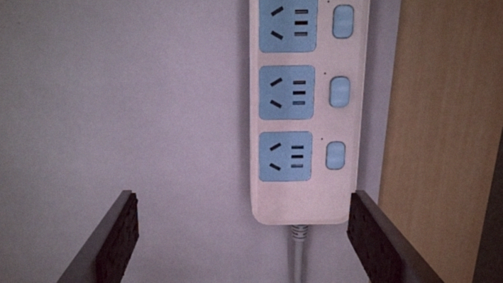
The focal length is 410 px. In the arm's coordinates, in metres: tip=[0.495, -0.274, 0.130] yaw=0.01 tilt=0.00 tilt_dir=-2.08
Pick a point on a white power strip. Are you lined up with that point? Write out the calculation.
White power strip: at (290, 81)
Spot straight below the gripper: (239, 140)
Offset right in the image ≈ 0.029 m
Offset up in the image ≈ 0.047 m
Image right, in the arm's axes = (cos(yaw), sin(yaw)) = (cos(0.01), sin(0.01)) = (1.000, 0.010)
Image up, in the arm's axes = (-sin(yaw), cos(yaw)) = (-0.010, 1.000)
Move = offset right × image right + offset up × image up = 0.029 × (1.000, 0.010) + 0.047 × (-0.010, 1.000) = (0.029, 0.047) m
Goal = tip + move = (0.495, -0.274) + (0.029, 0.047) = (0.524, -0.227) m
Length of the move = √(0.029² + 0.047²) = 0.055 m
Lined up (within 0.02 m)? 0.055 ≥ 0.02, so no
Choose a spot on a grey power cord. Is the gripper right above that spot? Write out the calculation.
Grey power cord: at (296, 260)
Spot straight below the gripper: (239, 140)
Offset right in the image ≈ 0.042 m
Offset up in the image ≈ -0.086 m
Image right, in the arm's axes = (cos(yaw), sin(yaw)) = (cos(0.01), sin(0.01)) = (1.000, 0.010)
Image up, in the arm's axes = (-sin(yaw), cos(yaw)) = (-0.010, 1.000)
Move = offset right × image right + offset up × image up = 0.042 × (1.000, 0.010) + (-0.086) × (-0.010, 1.000) = (0.043, -0.086) m
Goal = tip + move = (0.495, -0.274) + (0.043, -0.086) = (0.538, -0.360) m
Length of the move = √(0.043² + (-0.086)²) = 0.096 m
Lined up (within 0.02 m)? 0.096 ≥ 0.02, so no
